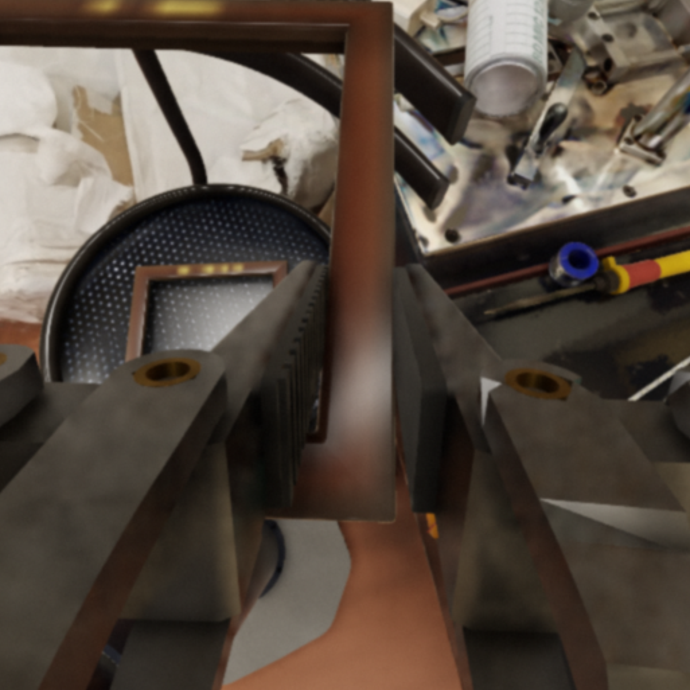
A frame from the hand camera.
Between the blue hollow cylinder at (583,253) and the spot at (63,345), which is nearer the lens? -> blue hollow cylinder at (583,253)
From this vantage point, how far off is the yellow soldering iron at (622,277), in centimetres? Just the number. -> 29.6
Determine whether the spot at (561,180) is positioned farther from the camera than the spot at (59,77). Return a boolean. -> false
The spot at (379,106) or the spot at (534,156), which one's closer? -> spot at (379,106)
